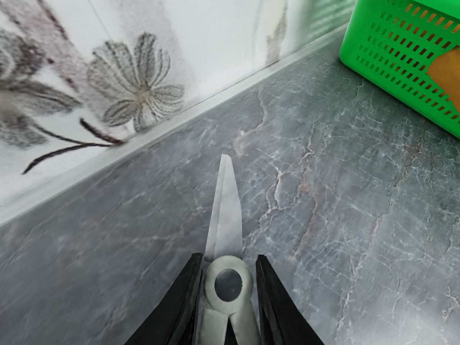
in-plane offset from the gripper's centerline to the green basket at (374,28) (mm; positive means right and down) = 167, -151
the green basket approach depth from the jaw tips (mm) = 191
